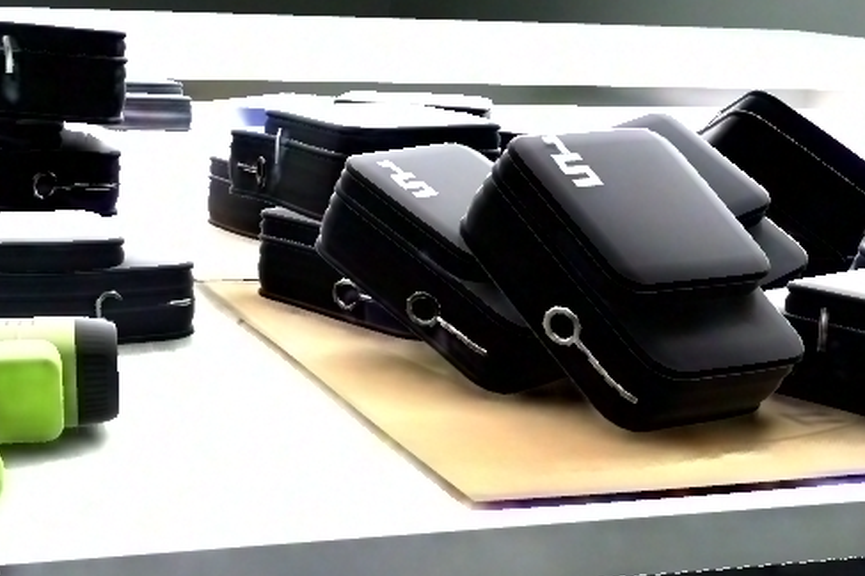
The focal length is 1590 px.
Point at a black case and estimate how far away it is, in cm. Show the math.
Pixel: (666, 285)
Edge pixels: (520, 135), (747, 414)
Apparent span = √((747 - 520)² + (414 - 135)²) = 360 px
Actual span ≈ 20.7 cm
Depth = focal length · actual span / apparent span = 1590 · 20.7 / 360 = 91.4 cm
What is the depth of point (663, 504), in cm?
78.2
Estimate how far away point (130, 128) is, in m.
2.252
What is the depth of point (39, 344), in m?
0.823
